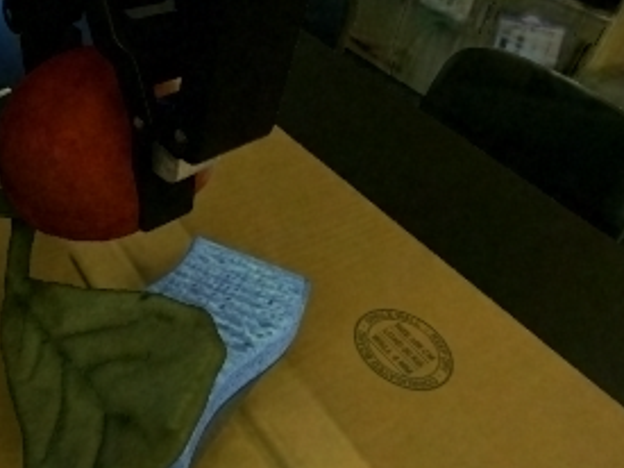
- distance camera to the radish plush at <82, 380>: 15 cm
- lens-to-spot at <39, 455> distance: 14 cm
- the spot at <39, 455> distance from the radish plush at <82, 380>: 2 cm
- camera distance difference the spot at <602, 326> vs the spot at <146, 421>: 65 cm
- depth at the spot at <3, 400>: 24 cm
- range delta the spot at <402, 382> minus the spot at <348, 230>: -8 cm
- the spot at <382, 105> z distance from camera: 113 cm
